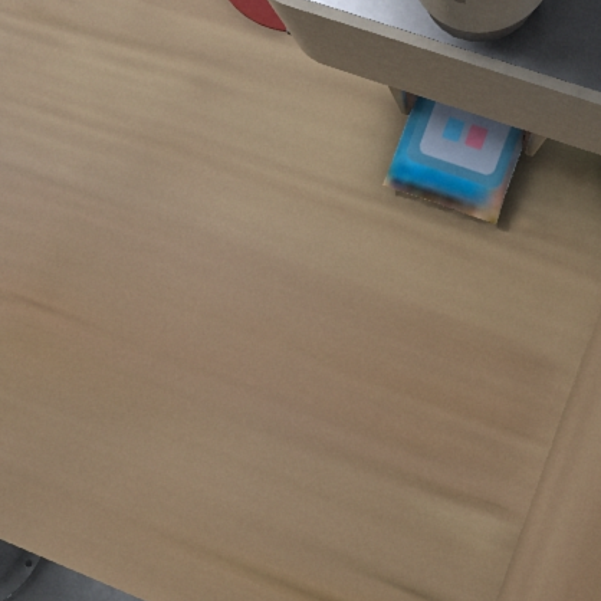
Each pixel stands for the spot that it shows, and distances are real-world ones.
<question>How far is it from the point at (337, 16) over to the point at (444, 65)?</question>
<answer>Estimated: 39 mm.</answer>
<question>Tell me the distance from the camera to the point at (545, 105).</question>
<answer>347 mm or so.</answer>
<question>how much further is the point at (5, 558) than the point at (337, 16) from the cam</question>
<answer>Around 558 mm deeper.</answer>
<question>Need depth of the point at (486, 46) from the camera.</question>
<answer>Estimated at 325 mm.</answer>
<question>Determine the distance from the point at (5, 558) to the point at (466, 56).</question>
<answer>The distance is about 704 mm.</answer>
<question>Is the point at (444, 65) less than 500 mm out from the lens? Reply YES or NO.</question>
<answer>YES</answer>
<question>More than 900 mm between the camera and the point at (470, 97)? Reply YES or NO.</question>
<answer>NO</answer>
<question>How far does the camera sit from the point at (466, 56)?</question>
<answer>About 326 mm from the camera.</answer>
